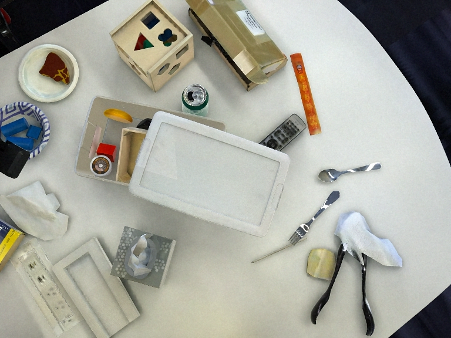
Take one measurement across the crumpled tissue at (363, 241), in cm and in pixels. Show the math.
Real size: about 16.3 cm
Endpoints: (338, 218), (389, 265)
Size in the image = sqrt((389 - 338)^2 + (265 - 218)^2) = 69 px
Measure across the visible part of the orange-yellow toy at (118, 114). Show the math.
Real size: about 6.9 cm
Endpoints: (105, 110), (132, 120)
Size in the image = sqrt((132 - 105)^2 + (120 - 110)^2) = 29 px
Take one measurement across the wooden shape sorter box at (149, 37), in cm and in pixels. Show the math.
Real size: about 18.8 cm
Endpoints: (129, 15), (179, 70)
Size in the image = sqrt((179 - 129)^2 + (70 - 15)^2) = 74 px
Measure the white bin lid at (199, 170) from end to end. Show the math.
Real size: about 33.9 cm
Endpoints: (139, 150), (280, 198)
Size in the image = sqrt((280 - 139)^2 + (198 - 150)^2) = 149 px
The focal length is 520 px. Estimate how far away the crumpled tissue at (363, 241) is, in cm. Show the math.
Distance from the camera = focal length * real size / size in the image = 520 * 16.3 / 69 = 122.8 cm
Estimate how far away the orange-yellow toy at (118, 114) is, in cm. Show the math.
Distance from the camera = focal length * real size / size in the image = 520 * 6.9 / 29 = 123.7 cm
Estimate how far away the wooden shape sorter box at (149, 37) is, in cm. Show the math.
Distance from the camera = focal length * real size / size in the image = 520 * 18.8 / 74 = 132.1 cm
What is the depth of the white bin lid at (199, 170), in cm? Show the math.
Distance from the camera = focal length * real size / size in the image = 520 * 33.9 / 149 = 118.3 cm
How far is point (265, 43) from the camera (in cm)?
129.0
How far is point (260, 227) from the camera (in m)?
1.174
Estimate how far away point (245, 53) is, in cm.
123.2
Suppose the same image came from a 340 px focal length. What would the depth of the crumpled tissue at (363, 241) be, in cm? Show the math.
Distance from the camera = focal length * real size / size in the image = 340 * 16.3 / 69 = 80.3 cm
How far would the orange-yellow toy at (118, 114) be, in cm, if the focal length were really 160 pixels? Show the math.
Distance from the camera = focal length * real size / size in the image = 160 * 6.9 / 29 = 38.1 cm
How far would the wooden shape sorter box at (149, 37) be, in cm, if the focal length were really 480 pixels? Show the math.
Distance from the camera = focal length * real size / size in the image = 480 * 18.8 / 74 = 121.9 cm
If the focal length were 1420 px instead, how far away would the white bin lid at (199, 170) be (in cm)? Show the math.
Distance from the camera = focal length * real size / size in the image = 1420 * 33.9 / 149 = 323.1 cm
